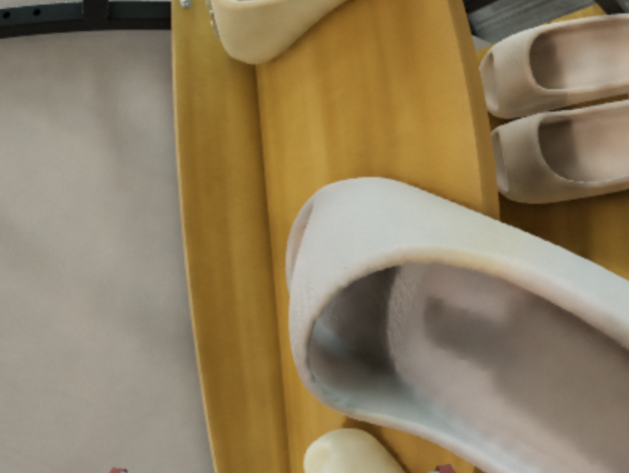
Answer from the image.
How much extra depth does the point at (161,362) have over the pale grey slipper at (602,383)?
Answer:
Roughly 262 mm
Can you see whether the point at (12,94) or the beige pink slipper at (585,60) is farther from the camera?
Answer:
The beige pink slipper at (585,60)
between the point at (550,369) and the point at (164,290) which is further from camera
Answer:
The point at (164,290)
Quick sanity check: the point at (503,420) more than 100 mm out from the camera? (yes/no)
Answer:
Yes
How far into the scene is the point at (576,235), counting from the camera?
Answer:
Roughly 447 mm
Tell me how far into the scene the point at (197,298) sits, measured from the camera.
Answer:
Roughly 335 mm
